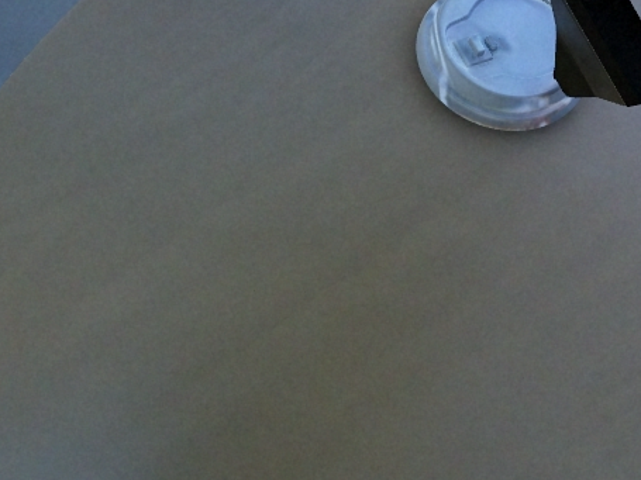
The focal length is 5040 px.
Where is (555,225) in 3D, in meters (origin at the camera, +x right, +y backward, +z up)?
(0.107, -2.283, 0.006)

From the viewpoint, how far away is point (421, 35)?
2.315m

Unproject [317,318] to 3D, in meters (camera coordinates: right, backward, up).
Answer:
(-0.001, -2.234, -0.035)

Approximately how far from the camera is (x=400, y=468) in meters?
2.202

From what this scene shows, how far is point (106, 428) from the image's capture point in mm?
2185

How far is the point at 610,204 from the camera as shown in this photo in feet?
7.527

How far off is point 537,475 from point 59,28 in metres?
0.302

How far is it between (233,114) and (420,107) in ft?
0.288

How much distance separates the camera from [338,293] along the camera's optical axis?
224.3 cm

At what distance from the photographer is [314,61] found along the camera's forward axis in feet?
7.564

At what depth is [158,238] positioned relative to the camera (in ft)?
7.351

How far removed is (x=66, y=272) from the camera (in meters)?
2.223

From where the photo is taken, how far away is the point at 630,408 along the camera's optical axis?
223.9cm

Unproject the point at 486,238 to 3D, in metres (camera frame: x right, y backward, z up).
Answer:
(0.075, -2.272, 0.001)
